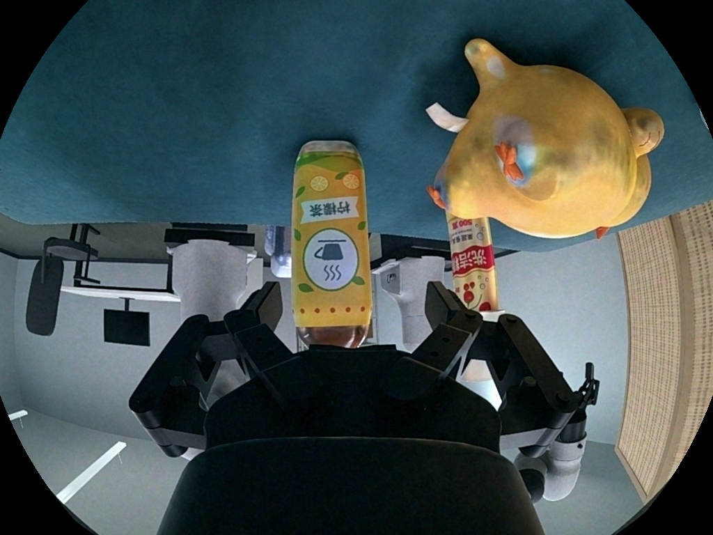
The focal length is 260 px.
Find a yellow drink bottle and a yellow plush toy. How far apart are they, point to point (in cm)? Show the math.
Yellow drink bottle: pixel (342, 243), depth ~ 18.6 cm
Yellow plush toy: pixel (581, 142), depth ~ 7.3 cm
Gap in the image plane ~ 11.2 cm
Depth gap = 18.6 - 7.3 = 11.3 cm
Total distance = sqrt(gap in the image plane**2 + depth gap**2) = sqrt(11.2**2 + 11.3**2) = 15.9 cm
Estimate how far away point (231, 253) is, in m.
0.43
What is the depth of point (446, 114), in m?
0.13
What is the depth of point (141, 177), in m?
0.21
